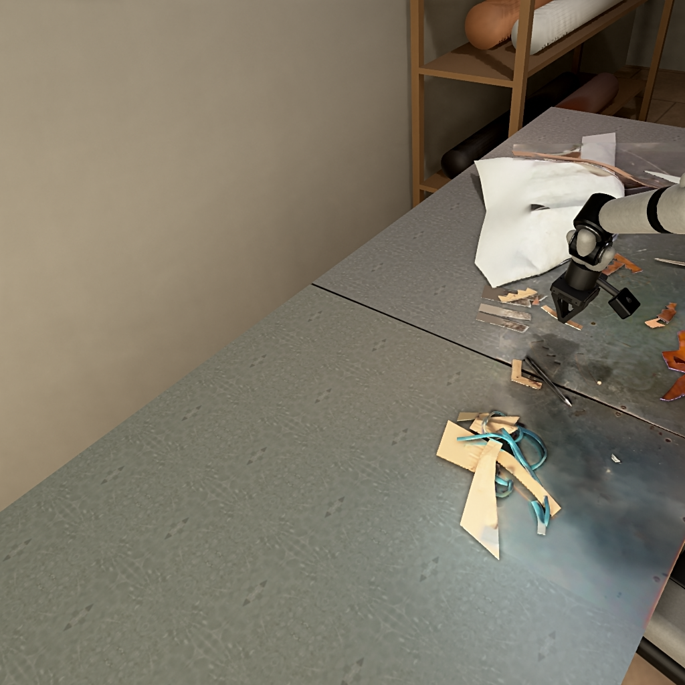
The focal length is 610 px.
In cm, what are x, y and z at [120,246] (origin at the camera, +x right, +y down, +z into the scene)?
(-69.9, -30.2, 191.8)

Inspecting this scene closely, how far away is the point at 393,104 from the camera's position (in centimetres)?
274.6

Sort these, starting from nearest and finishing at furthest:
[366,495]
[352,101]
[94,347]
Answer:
1. [366,495]
2. [94,347]
3. [352,101]

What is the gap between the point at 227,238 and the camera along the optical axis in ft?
7.406

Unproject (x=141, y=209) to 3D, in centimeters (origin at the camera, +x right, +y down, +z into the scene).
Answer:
(-63.6, -42.2, 192.9)

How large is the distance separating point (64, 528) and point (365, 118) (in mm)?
2147

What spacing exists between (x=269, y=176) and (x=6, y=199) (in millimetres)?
966

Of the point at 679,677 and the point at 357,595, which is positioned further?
the point at 679,677

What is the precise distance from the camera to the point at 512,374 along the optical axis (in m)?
1.166

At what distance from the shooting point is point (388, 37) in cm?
255.7

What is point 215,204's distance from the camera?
215.4 cm

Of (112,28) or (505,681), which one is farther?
(112,28)

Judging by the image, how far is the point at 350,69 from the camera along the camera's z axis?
2.447 meters

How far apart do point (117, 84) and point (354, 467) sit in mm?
1338

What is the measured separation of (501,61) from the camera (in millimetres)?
2637

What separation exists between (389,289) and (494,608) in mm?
769

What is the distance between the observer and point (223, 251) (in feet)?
7.439
